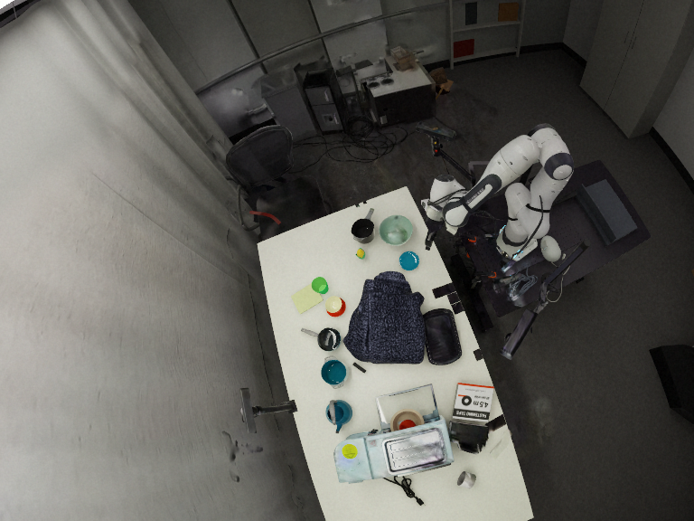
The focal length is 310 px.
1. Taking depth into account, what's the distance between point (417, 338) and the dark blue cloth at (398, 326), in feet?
0.3 ft
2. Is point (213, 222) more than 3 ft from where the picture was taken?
Yes
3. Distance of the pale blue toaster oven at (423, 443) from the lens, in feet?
3.3 ft
